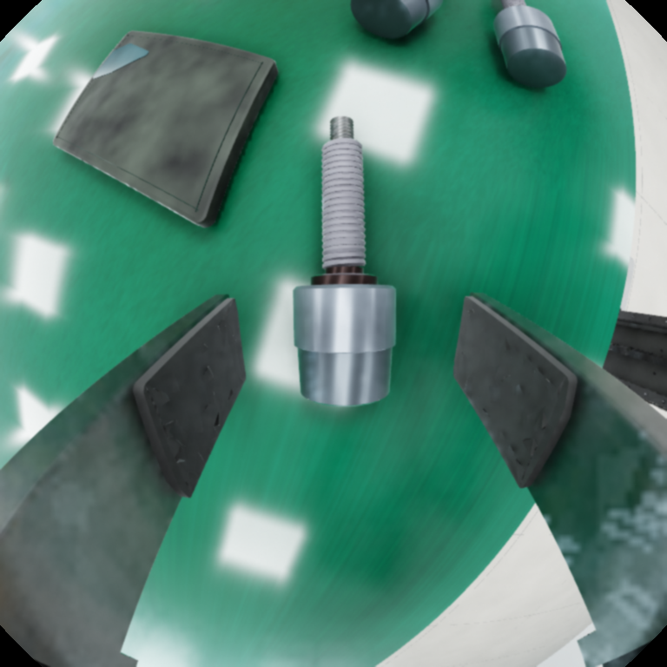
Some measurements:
Tell me how far into the scene the grey metal cylinder at (328, 314) sits, measured from the camera. Tell me briefly.
Depth: 3.2 inches.

Could you estimate how far the spot at pixel (539, 182) is from the camera? Tell me briefly.
About 4.0 inches.

Relative to the camera, is the grey coil spring at (346, 181) nearer than the spot at pixel (542, 468)?
No

How far apart, point to point, are the dark grey rectangular slab at (169, 97) and the grey coil spring at (346, 181)? Tell me briefly.
Best guess: 3.6 inches.

Checking: how far is the dark grey rectangular slab at (169, 97) from my camera right now? Tell me briefly.
About 3.5 inches from the camera.

Estimate how far from the lens the spot at pixel (446, 343) is. Answer in a sentence.
The camera is 4.4 inches from the spot at pixel (446, 343).

Please report the distance between the lens and the spot at pixel (125, 287). Answer in a sentence.
I'd estimate 4.4 inches.

